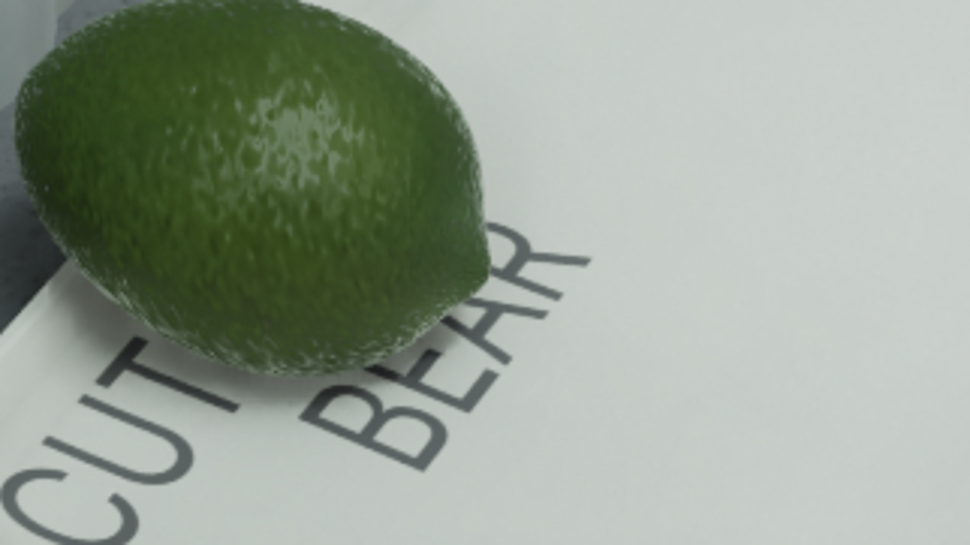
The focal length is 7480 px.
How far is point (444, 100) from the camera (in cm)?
134.3
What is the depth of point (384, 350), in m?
1.343
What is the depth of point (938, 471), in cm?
133.8
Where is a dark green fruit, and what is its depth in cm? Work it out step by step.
Location: (338, 194)
Opposite edges: (33, 207), (481, 162)
Span in pixels = sqrt((481 - 33)^2 + (207 - 162)^2) = 450 px
Actual span: about 8.0 cm
Depth = focal length * actual span / span in pixels = 7480 * 8.0 / 450 = 133.0 cm
